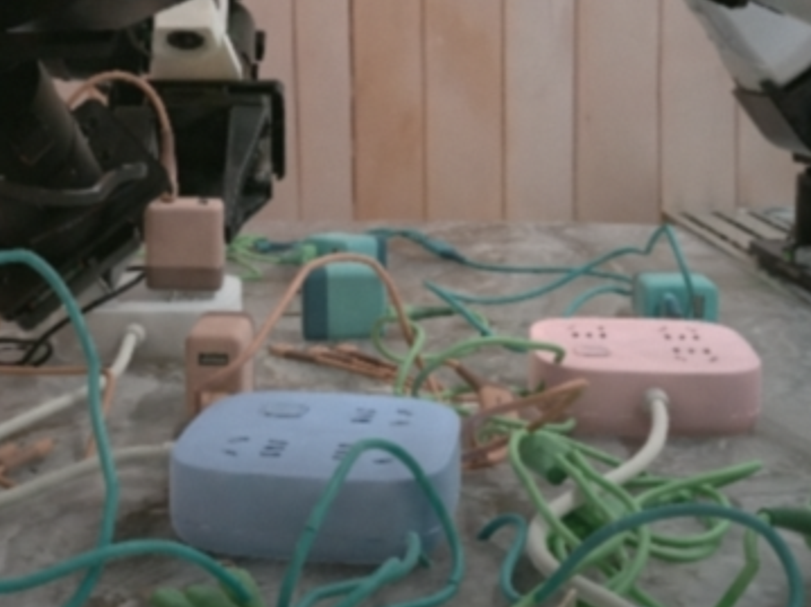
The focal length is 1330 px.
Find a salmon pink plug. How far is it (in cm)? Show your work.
Location: (186, 238)
Endpoints: (145, 224), (223, 224)
Apparent span = 223 − 145 = 78 px
True span ≈ 4.1 cm
Distance from the camera = focal length × true span / apparent span = 1330 × 4.1 / 78 = 69.9 cm
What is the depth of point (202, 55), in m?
0.71
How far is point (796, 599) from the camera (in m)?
0.33
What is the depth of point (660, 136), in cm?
120.8
